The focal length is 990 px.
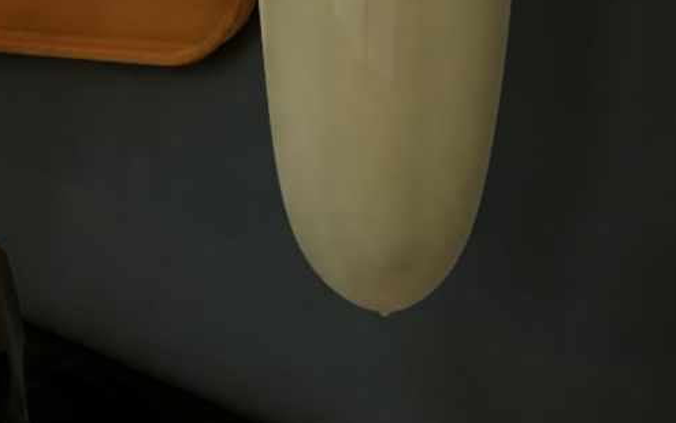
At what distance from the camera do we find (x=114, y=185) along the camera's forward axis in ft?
1.19

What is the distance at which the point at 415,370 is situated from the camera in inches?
12.31

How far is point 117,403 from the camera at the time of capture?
344mm

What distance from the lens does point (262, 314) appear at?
33.8 cm

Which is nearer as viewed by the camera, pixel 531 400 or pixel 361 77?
pixel 361 77

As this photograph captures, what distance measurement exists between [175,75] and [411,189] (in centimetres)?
20.9

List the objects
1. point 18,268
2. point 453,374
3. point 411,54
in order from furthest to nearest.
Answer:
point 18,268 > point 453,374 > point 411,54

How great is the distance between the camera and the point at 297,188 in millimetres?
155

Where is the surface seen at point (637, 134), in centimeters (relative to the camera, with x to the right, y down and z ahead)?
(8.1, -2.1, 27.1)

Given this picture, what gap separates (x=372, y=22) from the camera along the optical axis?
141 millimetres

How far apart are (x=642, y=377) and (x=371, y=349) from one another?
0.08 m

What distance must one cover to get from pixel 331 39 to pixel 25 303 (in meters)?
0.28

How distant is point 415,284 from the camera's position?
0.16 meters

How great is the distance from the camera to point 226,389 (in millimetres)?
349

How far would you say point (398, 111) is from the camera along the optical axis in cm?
14.4

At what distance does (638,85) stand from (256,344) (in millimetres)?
153

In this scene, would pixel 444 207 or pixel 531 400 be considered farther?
pixel 531 400

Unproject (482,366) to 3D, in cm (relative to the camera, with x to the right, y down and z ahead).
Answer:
(4.4, 4.7, 30.2)

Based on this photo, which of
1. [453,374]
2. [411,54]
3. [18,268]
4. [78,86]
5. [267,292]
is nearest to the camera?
[411,54]

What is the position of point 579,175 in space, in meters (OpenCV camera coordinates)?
(0.068, -0.010, 0.280)

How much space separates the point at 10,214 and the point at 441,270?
272 mm

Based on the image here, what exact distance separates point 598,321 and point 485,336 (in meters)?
0.04

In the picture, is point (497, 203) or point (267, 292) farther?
point (267, 292)
